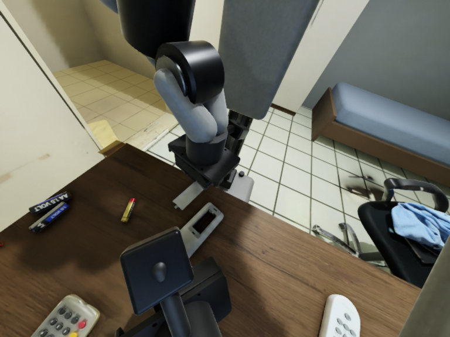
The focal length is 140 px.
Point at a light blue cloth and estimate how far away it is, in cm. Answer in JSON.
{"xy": [430, 222], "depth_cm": 62.1}
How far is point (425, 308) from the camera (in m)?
0.081
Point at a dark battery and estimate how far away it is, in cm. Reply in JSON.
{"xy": [53, 200], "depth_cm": 24.6}
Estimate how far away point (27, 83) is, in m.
0.520
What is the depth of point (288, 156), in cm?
159.1
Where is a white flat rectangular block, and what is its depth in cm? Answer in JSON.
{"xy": [193, 189], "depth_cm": 28.8}
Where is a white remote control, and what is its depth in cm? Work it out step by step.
Position in the image: (192, 240)
Opposite edges: (188, 221), (207, 236)
Span in the image = √((207 − 188)² + (236 − 221)²) = 24 px
True span ≈ 4.5 cm
Depth = focal length × true span / span in the image = 140 × 4.5 / 24 = 26.2 cm
